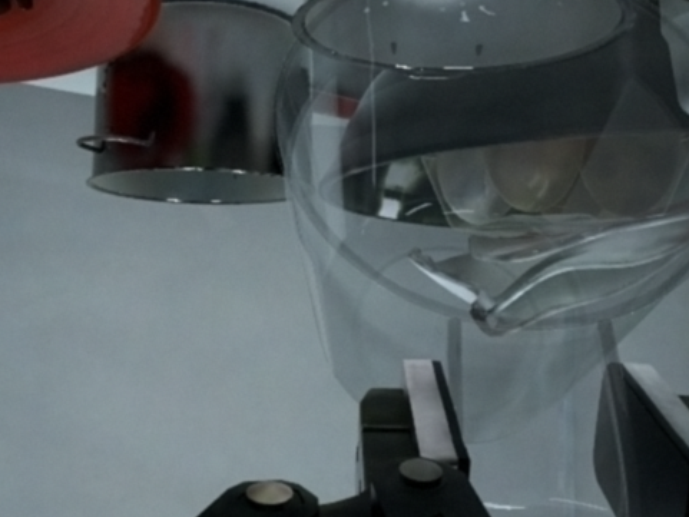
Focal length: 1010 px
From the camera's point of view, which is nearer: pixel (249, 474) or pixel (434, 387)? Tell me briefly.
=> The nearer one is pixel (434, 387).
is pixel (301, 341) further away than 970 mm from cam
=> no
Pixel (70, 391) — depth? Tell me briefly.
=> I'd say 637 mm.
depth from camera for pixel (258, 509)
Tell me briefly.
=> Approximately 113 mm.
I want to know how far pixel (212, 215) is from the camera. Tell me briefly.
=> Somewhere near 713 mm.
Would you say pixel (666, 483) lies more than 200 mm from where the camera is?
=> no
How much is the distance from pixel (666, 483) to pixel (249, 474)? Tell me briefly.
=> 608 mm or so.
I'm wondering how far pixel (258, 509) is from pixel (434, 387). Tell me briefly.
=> About 45 mm apart.
